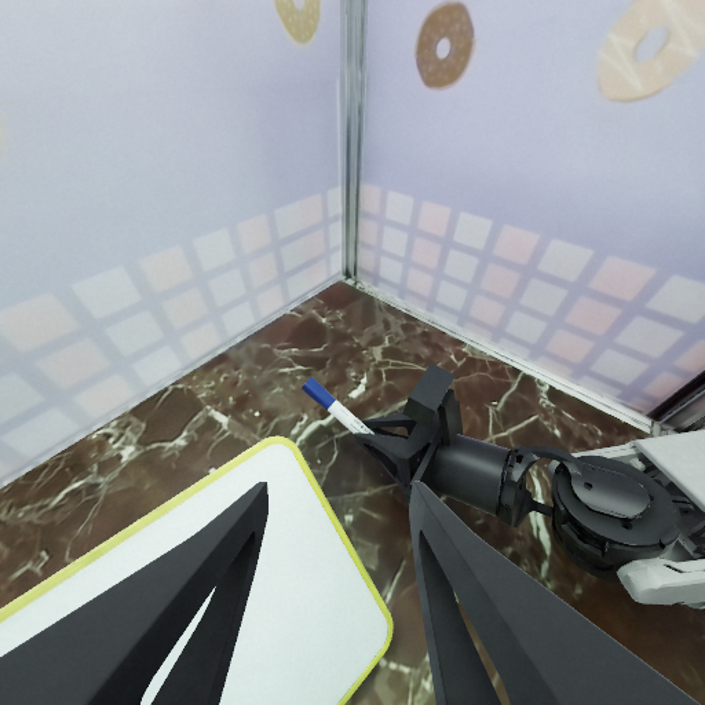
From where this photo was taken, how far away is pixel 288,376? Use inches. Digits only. 19.7
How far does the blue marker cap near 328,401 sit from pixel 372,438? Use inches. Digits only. 2.6
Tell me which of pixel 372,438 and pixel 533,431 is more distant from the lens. pixel 533,431
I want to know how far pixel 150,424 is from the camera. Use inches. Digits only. 17.0
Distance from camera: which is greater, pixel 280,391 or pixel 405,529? pixel 280,391
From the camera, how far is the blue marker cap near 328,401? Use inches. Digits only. 13.5
